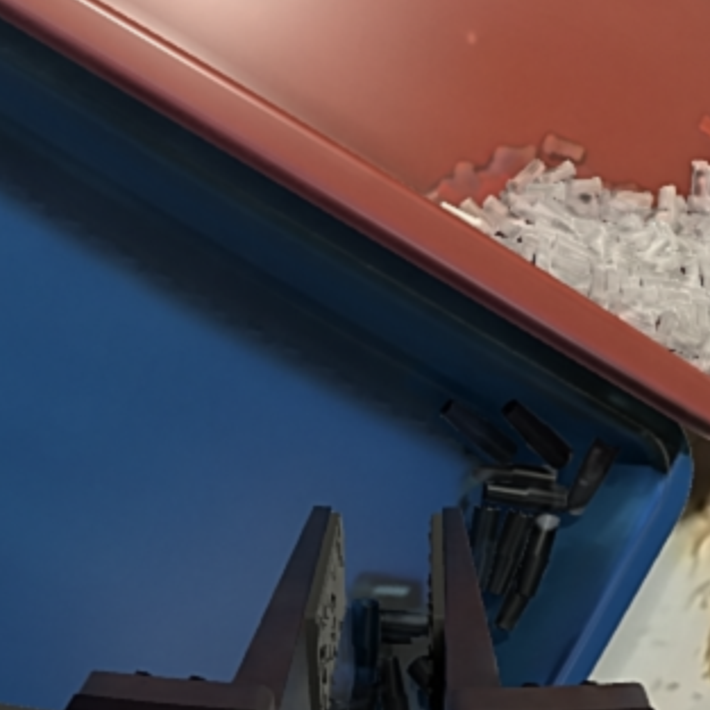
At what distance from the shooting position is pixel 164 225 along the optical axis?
0.751ft

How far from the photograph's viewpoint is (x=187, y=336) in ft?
0.761

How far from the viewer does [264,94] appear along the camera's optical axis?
0.234 m

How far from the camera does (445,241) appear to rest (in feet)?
0.644

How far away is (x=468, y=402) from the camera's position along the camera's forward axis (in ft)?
0.817

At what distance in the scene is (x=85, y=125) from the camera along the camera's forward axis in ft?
0.652

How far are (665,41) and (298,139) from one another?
0.147 m

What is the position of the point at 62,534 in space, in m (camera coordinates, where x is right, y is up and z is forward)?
(-0.078, -0.048, 0.227)

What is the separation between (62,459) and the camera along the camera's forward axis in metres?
0.226

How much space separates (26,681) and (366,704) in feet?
0.314

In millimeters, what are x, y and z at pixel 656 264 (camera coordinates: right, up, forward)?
(88, 26, 249)

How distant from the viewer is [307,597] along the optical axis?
0.152 m

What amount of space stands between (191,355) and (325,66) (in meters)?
0.087

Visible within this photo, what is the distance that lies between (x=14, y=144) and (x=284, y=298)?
0.084 m

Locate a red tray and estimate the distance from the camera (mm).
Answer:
[522,5], 252 mm
